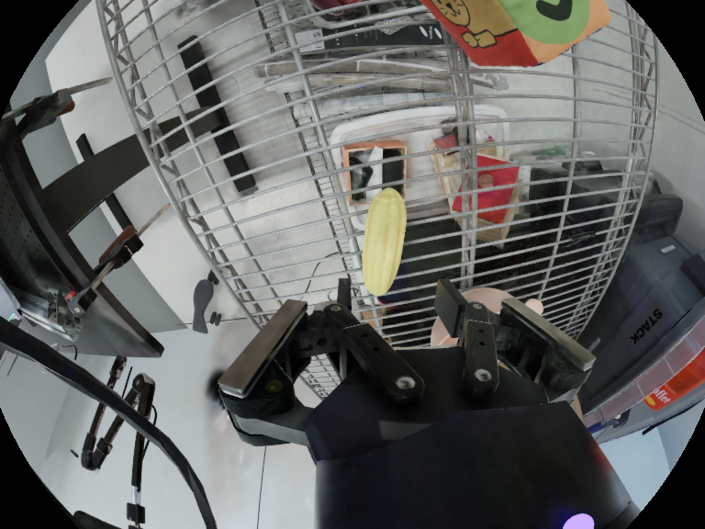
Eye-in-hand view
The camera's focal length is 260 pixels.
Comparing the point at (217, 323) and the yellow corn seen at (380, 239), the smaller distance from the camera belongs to the yellow corn seen at (380, 239).
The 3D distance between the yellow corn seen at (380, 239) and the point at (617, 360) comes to 64.2 cm.
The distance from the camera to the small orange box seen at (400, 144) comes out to 52.1 cm.
